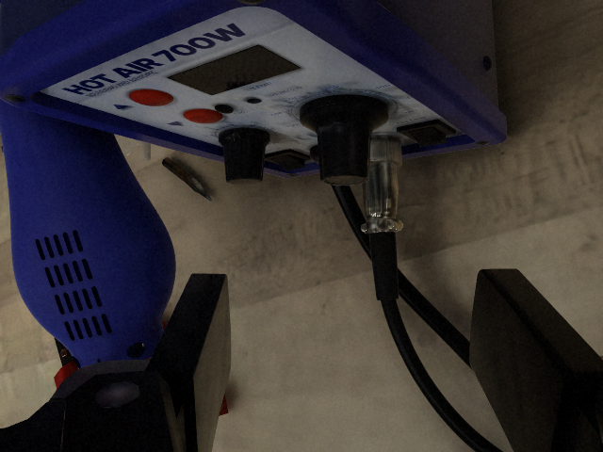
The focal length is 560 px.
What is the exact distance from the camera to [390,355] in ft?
0.728

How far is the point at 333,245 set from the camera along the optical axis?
0.242 m

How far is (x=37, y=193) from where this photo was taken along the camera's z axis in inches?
7.24

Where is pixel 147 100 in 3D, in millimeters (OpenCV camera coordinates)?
(-43, -35, 155)

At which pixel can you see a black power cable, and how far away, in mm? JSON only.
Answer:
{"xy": [420, 300], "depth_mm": 201}

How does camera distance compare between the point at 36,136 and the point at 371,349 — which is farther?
the point at 371,349

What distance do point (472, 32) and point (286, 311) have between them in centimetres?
13.9

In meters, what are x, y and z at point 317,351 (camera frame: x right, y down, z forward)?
(0.007, 0.054, 0.242)

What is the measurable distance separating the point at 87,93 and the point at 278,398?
0.519ft

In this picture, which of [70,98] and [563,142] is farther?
[563,142]

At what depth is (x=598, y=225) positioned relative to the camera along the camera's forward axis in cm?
18.3

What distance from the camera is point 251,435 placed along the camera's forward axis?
25.9 centimetres

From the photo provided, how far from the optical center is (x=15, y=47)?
134 millimetres

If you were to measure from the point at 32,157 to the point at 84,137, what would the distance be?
0.69 inches

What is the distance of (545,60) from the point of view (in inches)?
7.77

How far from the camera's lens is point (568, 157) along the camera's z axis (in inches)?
7.49

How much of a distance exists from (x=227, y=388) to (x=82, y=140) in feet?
0.460

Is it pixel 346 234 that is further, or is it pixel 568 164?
pixel 346 234
